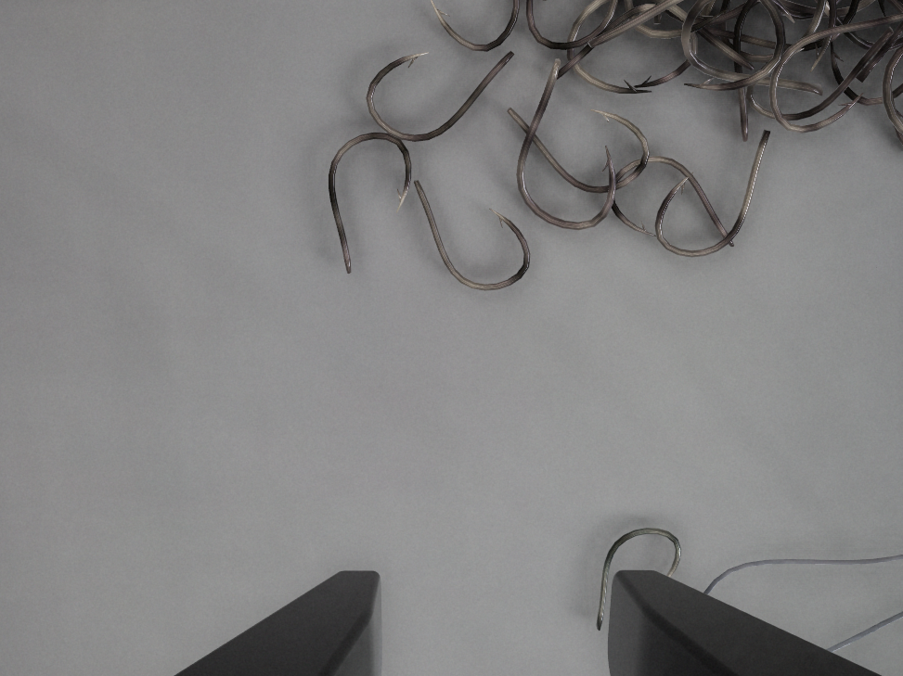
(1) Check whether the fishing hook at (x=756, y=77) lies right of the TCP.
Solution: Yep.
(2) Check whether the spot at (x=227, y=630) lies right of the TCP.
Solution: Nope.
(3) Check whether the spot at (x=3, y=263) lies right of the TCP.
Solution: Nope.
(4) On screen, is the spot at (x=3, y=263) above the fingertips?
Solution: Yep.
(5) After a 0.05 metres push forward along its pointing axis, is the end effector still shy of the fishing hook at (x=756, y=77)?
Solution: Nope.
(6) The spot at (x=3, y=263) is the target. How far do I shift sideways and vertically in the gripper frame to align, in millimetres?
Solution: The sideways and vertical offset from the gripper's axis to the spot at (x=3, y=263) is 57 millimetres to the left and 25 millimetres up.
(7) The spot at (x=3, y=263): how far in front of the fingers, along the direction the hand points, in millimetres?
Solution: Projected onto the approach axis, the distance from the fingertips to the spot at (x=3, y=263) comes to 33 millimetres.
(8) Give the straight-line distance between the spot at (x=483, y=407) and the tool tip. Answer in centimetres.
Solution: Measured at the fingertips, my distance to the spot at (x=483, y=407) is 3 centimetres.
